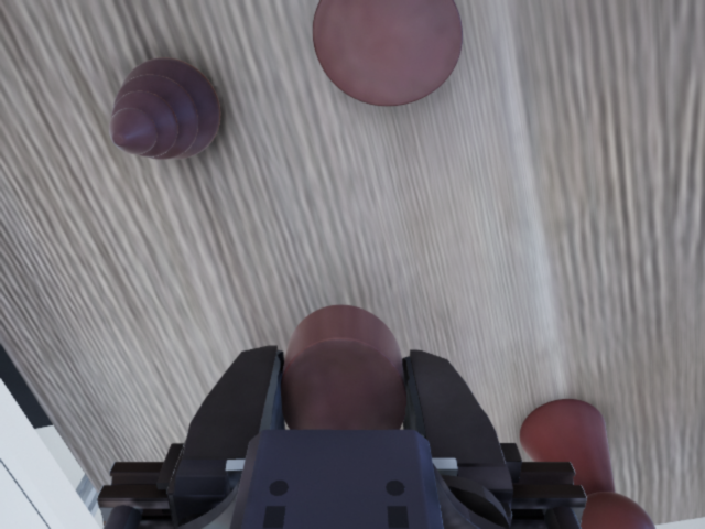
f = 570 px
i need the depth for the spot at pixel (568, 374)
Don't use digits. Answer: twenty-five centimetres
From where this photo was taken, how far away is the spot at pixel (299, 476)? Don't use digits. Answer: eight centimetres
How far does the spot at pixel (109, 504) lie from the point of view of this shot? Don't use digits. Answer: twelve centimetres
